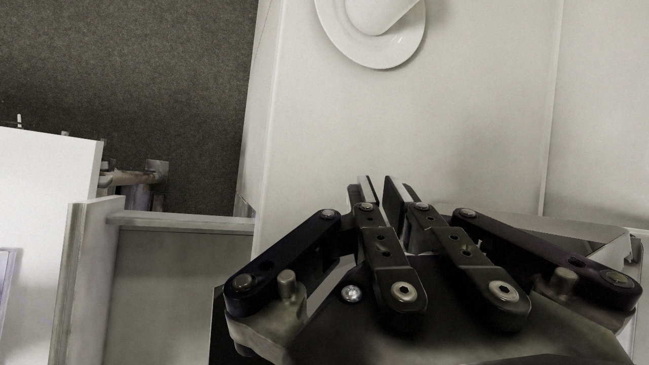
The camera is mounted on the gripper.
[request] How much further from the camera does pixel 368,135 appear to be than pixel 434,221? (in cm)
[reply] Around 31.3 centimetres
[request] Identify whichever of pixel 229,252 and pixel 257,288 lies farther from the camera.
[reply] Pixel 229,252
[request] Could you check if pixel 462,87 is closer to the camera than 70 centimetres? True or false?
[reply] True
